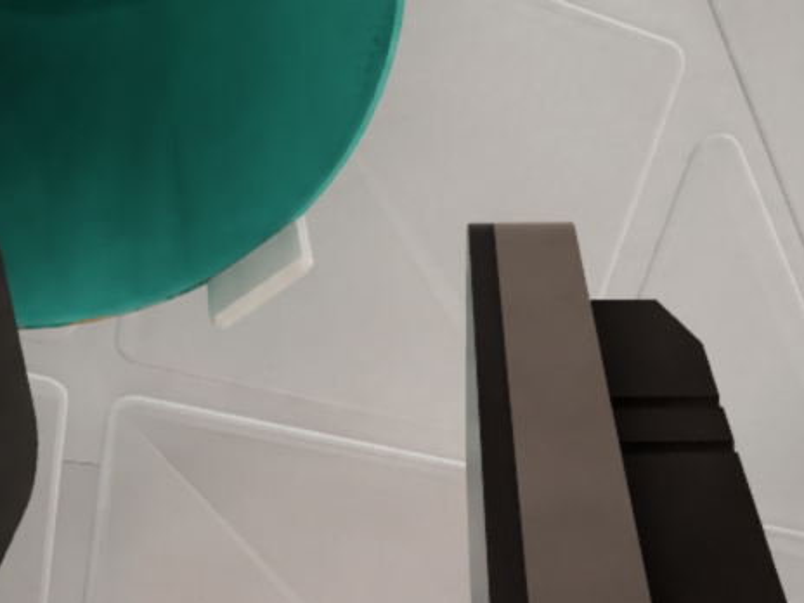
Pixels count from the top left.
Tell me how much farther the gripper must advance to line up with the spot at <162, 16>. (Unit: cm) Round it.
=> 13 cm
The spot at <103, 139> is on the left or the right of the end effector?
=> Left
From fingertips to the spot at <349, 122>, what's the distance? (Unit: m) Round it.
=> 0.07 m
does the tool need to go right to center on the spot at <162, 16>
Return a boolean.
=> False
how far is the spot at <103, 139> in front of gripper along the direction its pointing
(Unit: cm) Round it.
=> 10 cm
